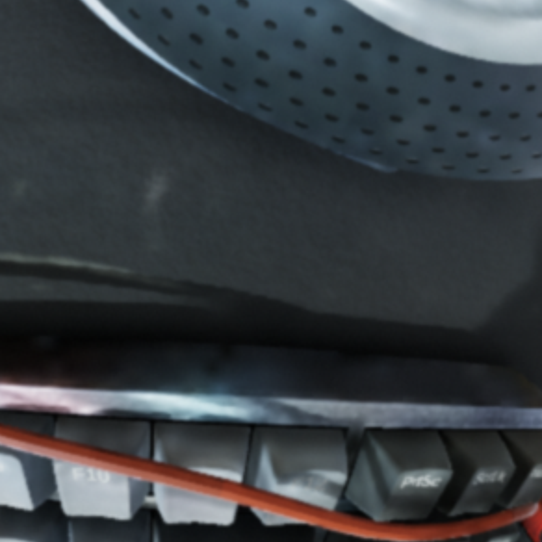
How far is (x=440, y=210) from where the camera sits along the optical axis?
0.337 ft

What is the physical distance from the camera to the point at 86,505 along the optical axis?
6.0 cm

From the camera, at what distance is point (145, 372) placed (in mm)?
76

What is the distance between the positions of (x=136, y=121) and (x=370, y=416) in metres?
0.079

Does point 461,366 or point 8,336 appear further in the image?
point 461,366

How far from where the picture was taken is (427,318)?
0.107 metres

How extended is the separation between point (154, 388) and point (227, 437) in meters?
0.016

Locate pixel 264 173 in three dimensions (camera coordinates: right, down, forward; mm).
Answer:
(-1, -22, 93)

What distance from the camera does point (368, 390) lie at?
0.269 ft

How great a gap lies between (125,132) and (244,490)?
0.076 meters

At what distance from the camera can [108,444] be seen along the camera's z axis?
6.2cm

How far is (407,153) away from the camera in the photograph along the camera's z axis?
0.063 meters

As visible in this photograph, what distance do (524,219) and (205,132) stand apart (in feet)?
0.296

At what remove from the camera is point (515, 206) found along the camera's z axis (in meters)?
0.107

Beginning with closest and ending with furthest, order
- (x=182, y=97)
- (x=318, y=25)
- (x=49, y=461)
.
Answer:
(x=318, y=25)
(x=49, y=461)
(x=182, y=97)

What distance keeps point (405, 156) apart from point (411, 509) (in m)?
0.067

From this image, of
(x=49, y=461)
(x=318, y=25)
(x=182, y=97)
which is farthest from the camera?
(x=182, y=97)

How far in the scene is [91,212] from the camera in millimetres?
87

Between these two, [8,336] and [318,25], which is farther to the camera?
[8,336]

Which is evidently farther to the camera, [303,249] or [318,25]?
[303,249]

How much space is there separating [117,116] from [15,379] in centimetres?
6.0

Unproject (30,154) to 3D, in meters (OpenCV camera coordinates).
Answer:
(-0.052, -0.029, 0.082)

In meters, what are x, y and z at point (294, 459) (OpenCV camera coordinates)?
(0.005, 0.032, 0.067)
